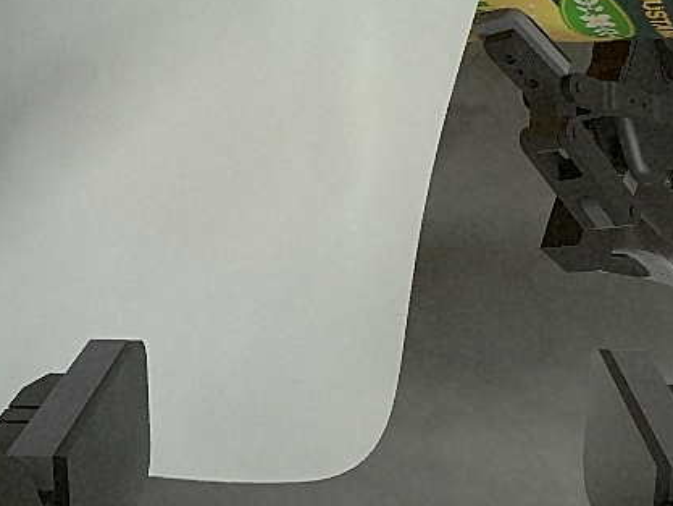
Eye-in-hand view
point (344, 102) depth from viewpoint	33.1 cm
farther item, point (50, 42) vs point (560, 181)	Point (560, 181)
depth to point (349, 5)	32.7 cm
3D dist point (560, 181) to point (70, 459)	35.7 cm
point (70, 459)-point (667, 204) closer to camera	Point (70, 459)
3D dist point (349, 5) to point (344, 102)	2.9 cm
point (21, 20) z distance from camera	22.4 cm
